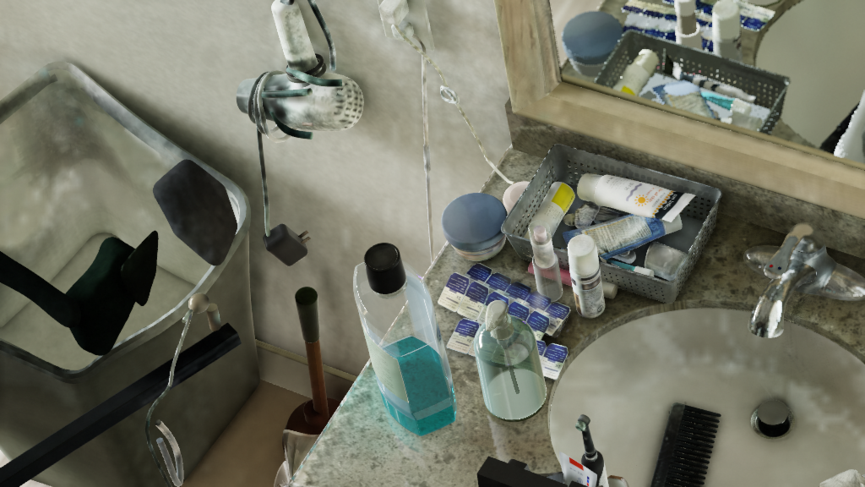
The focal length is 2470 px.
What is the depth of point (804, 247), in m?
2.87
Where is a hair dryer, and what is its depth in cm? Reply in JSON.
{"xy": [301, 95], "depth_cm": 317.2}
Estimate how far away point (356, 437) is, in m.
2.89
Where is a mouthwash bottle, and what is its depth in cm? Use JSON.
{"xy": [423, 400], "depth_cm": 283.7}
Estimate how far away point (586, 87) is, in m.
2.99
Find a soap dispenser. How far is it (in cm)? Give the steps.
Position in the image: (517, 375)
Edges: (477, 367), (538, 354)
Size in pixels = √((538 − 477)² + (367 − 354)²) = 62 px
Actual size ≈ 7.2 cm
Distance from the camera = focal length × actual size / size in pixels = 2470 × 7.2 / 62 = 286.8 cm
